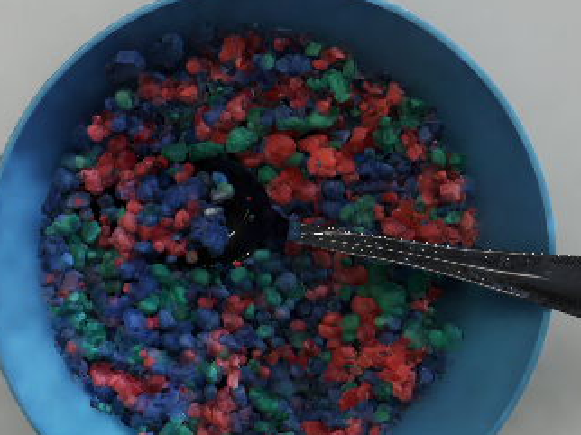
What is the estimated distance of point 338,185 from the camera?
10.28 inches

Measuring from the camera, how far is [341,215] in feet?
0.864

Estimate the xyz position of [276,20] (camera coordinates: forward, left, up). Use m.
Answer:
(0.238, 0.005, 0.064)

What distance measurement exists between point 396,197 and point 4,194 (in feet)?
0.435

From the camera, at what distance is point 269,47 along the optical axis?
0.247 m

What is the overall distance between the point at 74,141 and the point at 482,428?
15.9 centimetres

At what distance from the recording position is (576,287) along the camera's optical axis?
238 mm

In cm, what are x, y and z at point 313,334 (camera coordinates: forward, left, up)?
(27.6, -0.7, -4.3)

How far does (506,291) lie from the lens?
0.794ft

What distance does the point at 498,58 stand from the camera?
30.5 cm

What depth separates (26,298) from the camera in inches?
9.14

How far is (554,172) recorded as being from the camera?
1.026 feet
